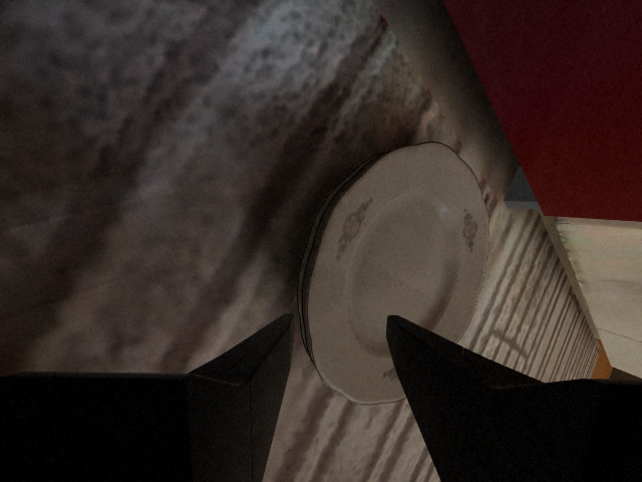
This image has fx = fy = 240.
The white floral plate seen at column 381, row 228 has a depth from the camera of 16 centimeters.
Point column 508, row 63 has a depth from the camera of 14 centimeters.
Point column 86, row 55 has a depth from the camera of 10 centimeters.
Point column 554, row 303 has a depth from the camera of 49 centimeters.
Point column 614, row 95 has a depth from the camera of 13 centimeters.
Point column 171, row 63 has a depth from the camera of 11 centimeters.
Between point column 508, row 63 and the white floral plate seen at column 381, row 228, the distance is 12 centimeters.
